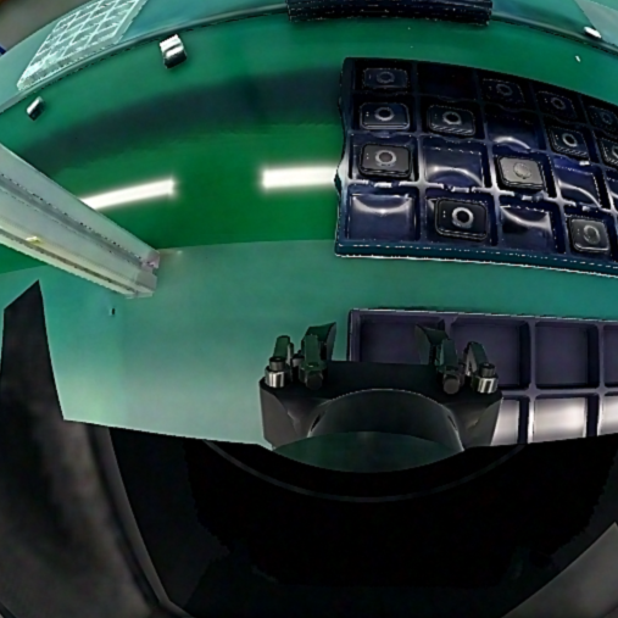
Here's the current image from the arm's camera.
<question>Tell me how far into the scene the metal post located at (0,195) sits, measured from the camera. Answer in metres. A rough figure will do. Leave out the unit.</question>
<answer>0.15</answer>
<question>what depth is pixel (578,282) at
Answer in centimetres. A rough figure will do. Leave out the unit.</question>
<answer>28</answer>
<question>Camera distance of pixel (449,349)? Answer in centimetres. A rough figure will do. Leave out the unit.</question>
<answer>14</answer>
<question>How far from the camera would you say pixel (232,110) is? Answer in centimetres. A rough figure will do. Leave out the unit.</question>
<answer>38</answer>
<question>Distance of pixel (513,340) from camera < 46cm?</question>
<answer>Yes.</answer>
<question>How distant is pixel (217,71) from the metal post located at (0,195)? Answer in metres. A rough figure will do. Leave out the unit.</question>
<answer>0.36</answer>
